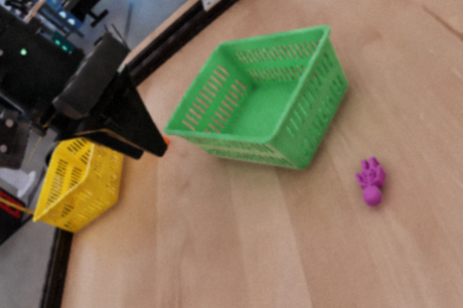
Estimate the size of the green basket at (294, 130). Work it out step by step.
Real size ~ 12.7 cm
Edge pixels: (230, 158), (295, 29)
Size in pixels = sqrt((295 - 230)**2 + (158 - 29)**2) = 144 px
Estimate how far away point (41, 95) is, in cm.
32.4
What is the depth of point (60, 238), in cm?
57.5
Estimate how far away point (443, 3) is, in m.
0.32
